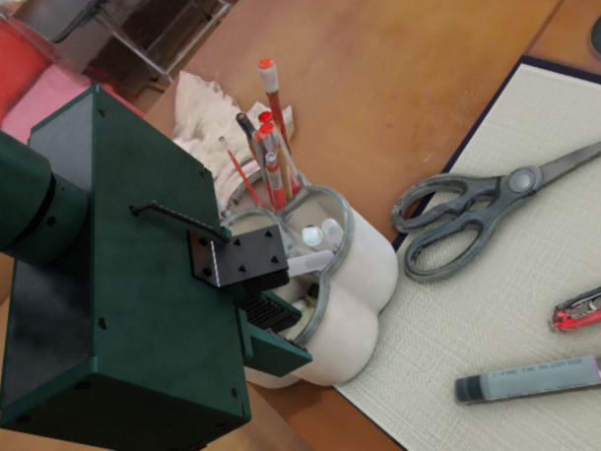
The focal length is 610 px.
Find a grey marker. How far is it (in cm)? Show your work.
Position in the image: (538, 383)
Edge pixels: (455, 392), (597, 369)
Apparent size = sqrt((597 - 455)^2 + (392 - 369)^2) = 144 px
Real size: about 8.9 cm
Distance from the camera = focal length * real size / apparent size = 610 * 8.9 / 144 = 37.7 cm
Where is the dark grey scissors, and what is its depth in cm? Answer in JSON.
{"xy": [521, 185], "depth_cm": 44.9}
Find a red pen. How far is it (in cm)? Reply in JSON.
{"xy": [269, 86], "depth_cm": 39.5}
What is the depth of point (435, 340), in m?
0.434
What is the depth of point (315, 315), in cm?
38.4
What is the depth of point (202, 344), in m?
0.259
